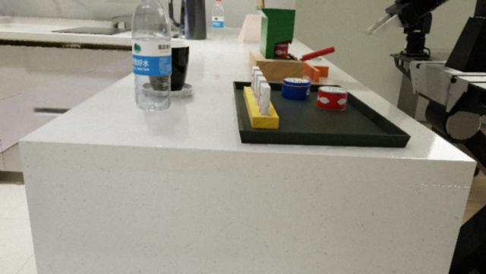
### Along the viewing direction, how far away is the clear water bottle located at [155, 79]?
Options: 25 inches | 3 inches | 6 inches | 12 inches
25 inches

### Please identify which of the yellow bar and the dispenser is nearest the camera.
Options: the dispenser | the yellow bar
the yellow bar

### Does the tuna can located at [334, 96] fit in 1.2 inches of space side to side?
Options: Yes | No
No

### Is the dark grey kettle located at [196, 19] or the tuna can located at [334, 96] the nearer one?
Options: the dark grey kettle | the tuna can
the tuna can

